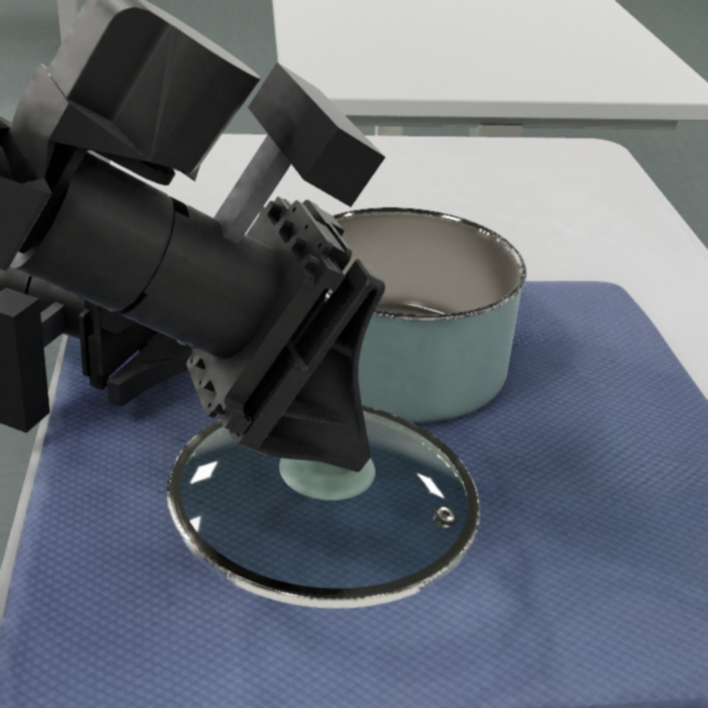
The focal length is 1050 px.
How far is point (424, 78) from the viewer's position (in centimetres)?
142.8

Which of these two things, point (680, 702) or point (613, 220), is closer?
point (680, 702)

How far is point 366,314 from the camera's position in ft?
1.535

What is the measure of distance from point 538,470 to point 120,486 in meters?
0.274

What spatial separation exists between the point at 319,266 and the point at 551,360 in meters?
0.398

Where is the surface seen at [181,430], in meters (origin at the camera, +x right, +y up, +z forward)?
(-0.119, -0.052, 0.720)

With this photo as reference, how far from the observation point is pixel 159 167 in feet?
1.414

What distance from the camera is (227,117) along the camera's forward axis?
423mm

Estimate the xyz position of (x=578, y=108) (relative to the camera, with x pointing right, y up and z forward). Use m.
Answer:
(0.296, 0.324, 1.383)

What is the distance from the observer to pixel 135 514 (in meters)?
0.645

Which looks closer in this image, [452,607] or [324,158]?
[324,158]

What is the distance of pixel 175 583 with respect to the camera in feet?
1.965

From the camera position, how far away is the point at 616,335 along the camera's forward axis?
854 millimetres

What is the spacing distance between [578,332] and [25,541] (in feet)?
1.515

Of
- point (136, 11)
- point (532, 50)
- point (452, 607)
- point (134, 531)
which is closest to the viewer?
point (136, 11)

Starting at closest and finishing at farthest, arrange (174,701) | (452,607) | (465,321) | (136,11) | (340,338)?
1. (136,11)
2. (340,338)
3. (174,701)
4. (452,607)
5. (465,321)

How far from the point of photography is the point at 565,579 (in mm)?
616

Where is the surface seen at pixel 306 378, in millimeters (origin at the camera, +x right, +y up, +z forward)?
(-21, -11, 473)

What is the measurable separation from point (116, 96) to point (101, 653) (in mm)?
300

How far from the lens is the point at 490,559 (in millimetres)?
628

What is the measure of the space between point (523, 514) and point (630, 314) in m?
0.287

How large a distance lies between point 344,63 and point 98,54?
3.670 feet

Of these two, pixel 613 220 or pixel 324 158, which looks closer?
pixel 324 158
